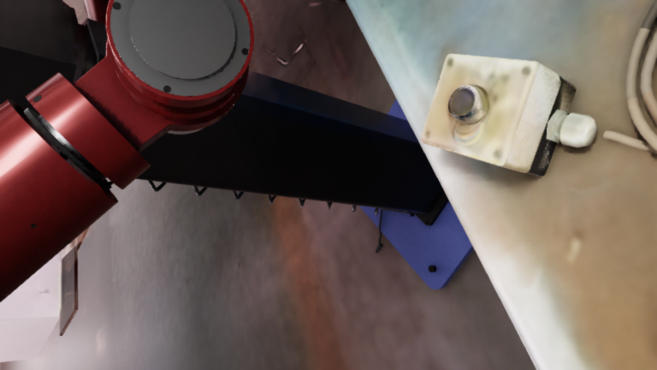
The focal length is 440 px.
Query: How far apart are the push button box at pixel (466, 108) and the coiled grey cable at pixel (622, 138) in real space, point to point? Tell me briefly.
Result: Somewhere around 103 mm.
Query: distance pixel (645, 252) and pixel (175, 167)
Tell me briefly.
Result: Estimated: 559 mm.
Query: Relative to the camera, is pixel (281, 310) nearer than the coiled grey cable at pixel (622, 138)?
Result: No
Query: Is pixel (417, 224) further back in the scene than the push button box at pixel (466, 108)?
Result: Yes
Query: Of pixel (452, 343) and pixel (175, 167), which has the smaller depth? Tell me briefly.
Result: Pixel (175, 167), it seems.
Query: Is it pixel (563, 149) or pixel (645, 252) that's closer to the camera? Tell me briefly.
Result: Pixel (645, 252) is in front.
Query: distance from pixel (452, 343) to pixel (571, 354)? Tell me briefly.
Result: It comes to 749 mm.
Query: If I'm looking through this camera, how far away is pixel (571, 354)? Tell me briefly.
Result: 307 mm from the camera.
